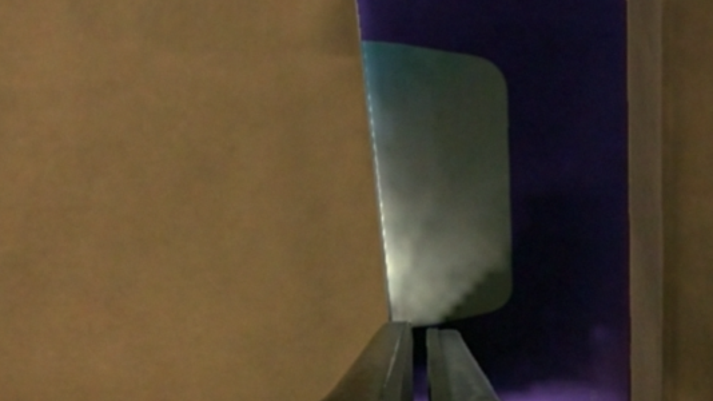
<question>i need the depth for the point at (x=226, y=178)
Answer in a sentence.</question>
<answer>The point at (x=226, y=178) appears at a camera distance of 0.192m.</answer>
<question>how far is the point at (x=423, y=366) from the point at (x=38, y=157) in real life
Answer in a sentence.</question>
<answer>Measured in 3D, the distance from the point at (x=38, y=157) to the point at (x=423, y=366) is 0.096m.</answer>
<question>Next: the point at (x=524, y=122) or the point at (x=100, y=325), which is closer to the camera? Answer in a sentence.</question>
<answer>Of the two, the point at (x=524, y=122) and the point at (x=100, y=325), the one nearest the camera is the point at (x=524, y=122).</answer>
